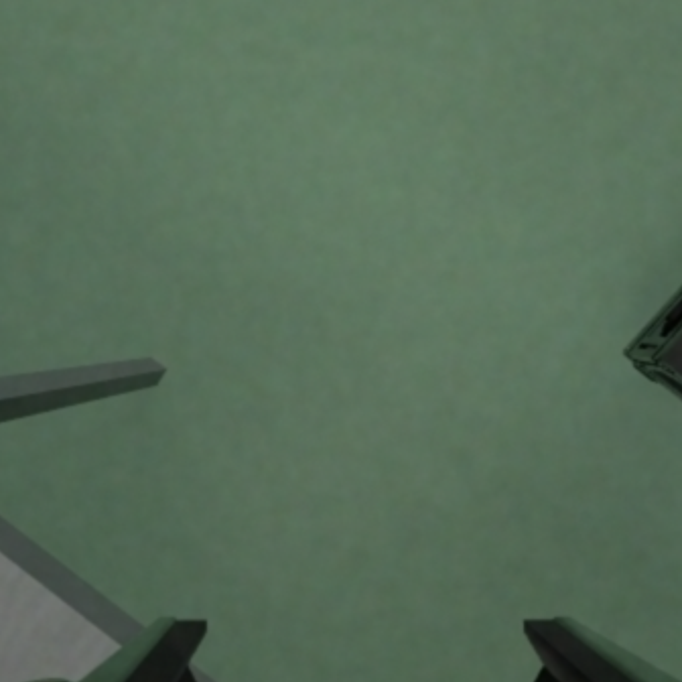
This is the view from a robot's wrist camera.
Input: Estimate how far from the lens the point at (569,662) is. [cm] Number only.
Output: 11.4
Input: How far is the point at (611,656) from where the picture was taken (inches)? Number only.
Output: 4.5
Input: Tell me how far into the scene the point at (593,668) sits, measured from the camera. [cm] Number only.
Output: 11.0
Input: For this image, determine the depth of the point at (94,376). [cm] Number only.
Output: 90.2
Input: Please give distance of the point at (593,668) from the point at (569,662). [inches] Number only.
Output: 0.2
